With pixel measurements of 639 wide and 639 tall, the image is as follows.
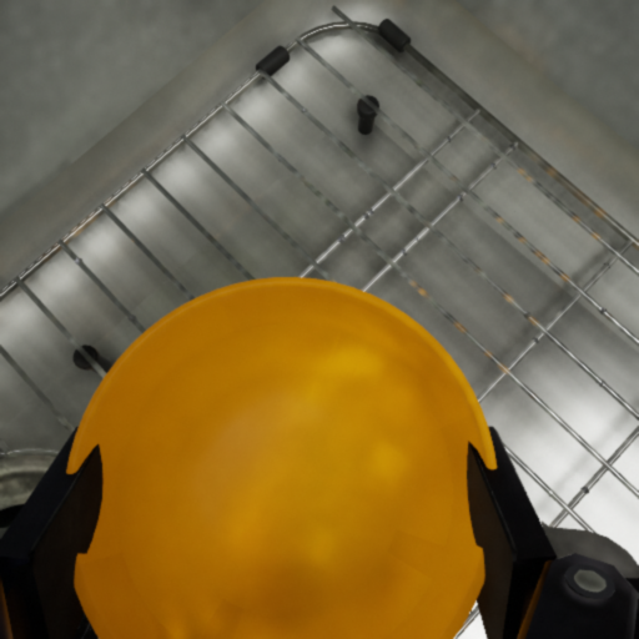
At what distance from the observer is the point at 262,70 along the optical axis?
0.341 meters

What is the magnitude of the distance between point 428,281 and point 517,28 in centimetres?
12.9

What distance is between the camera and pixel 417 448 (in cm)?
13.0

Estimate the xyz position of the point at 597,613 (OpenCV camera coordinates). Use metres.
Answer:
(0.033, 0.035, 0.078)

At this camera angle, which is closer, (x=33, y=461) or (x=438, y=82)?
(x=33, y=461)

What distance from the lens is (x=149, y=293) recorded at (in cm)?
34.0

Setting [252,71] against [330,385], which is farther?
[252,71]

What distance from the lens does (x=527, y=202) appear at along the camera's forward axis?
346mm

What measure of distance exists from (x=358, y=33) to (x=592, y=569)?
321 millimetres

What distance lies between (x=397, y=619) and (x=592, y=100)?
0.277 metres

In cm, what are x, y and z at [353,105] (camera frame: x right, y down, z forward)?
(1.9, -11.8, 36.2)

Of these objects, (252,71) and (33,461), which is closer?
(33,461)

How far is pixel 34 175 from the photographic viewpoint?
30.2 centimetres

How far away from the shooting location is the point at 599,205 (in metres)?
0.337

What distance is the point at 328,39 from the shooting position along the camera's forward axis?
0.363 metres

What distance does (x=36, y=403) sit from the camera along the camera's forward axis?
328 mm

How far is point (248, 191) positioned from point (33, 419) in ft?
0.527
